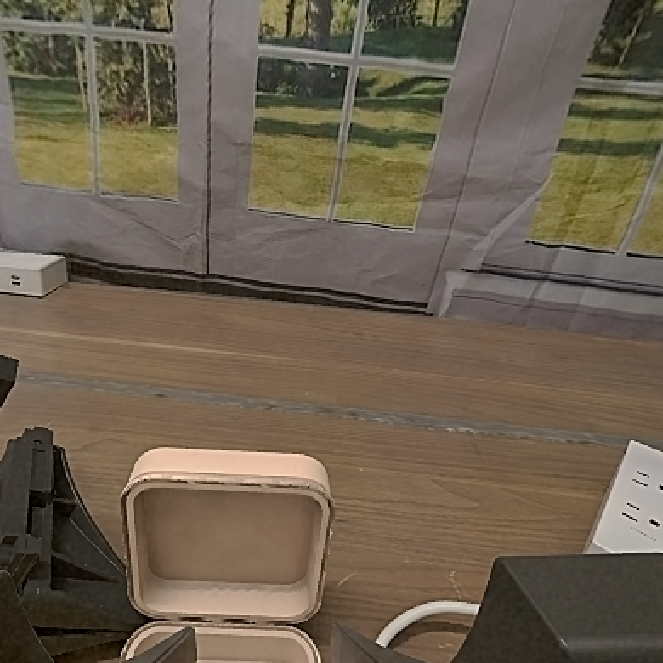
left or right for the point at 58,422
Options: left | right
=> left
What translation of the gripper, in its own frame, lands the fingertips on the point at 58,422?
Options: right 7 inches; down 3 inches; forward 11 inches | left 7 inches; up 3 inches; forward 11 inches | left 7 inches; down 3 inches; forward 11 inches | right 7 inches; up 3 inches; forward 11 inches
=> left 7 inches; down 3 inches; forward 11 inches
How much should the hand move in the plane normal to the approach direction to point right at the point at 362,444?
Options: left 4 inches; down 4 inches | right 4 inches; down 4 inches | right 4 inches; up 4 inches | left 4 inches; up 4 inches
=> right 4 inches; down 4 inches
